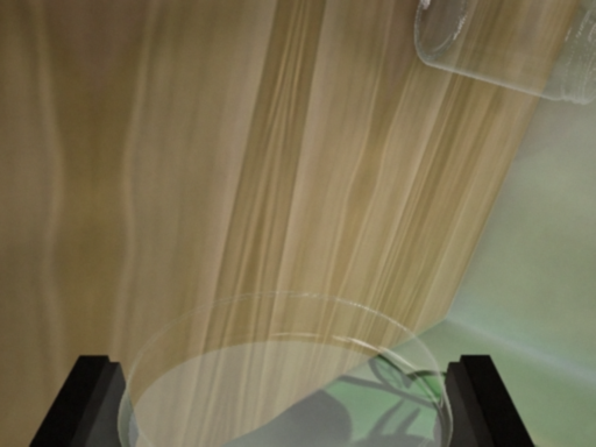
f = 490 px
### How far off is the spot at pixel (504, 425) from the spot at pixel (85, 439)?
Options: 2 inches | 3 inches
3 inches

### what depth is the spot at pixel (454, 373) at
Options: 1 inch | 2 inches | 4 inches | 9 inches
4 inches

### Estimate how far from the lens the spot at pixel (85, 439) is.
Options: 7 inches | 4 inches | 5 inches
4 inches

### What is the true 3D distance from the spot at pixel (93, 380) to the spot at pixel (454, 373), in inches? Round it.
3 inches

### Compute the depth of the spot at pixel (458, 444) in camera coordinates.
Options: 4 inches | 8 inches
4 inches

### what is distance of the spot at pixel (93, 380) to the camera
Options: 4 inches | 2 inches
4 inches

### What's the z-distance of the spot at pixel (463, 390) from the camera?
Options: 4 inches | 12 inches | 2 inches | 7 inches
4 inches

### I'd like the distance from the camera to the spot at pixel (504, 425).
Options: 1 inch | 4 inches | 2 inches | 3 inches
4 inches

